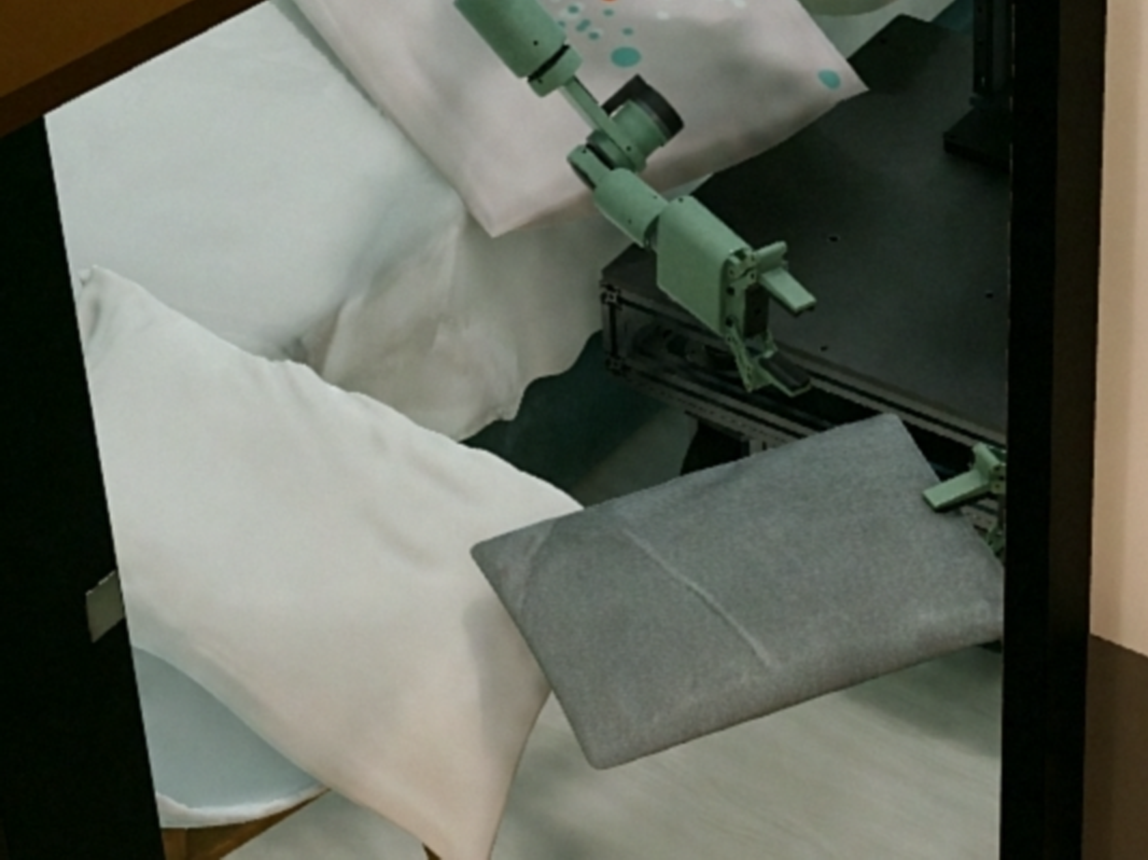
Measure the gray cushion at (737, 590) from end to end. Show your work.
Physical span ≈ 38.4 cm
Endpoints: (534, 658), (964, 515)
Span in pixels = √((964 - 534)² + (658 - 515)²) = 453 px
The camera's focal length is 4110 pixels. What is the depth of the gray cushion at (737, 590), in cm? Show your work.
Depth = focal length · physical span / span in pixels = 4110 · 38.4 / 453 = 348.4 cm
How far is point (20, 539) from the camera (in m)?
2.906
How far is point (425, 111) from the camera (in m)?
4.210
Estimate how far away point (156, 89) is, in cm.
432.0
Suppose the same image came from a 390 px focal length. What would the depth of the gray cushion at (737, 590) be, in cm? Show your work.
Depth = focal length · physical span / span in pixels = 390 · 38.4 / 453 = 33.1 cm
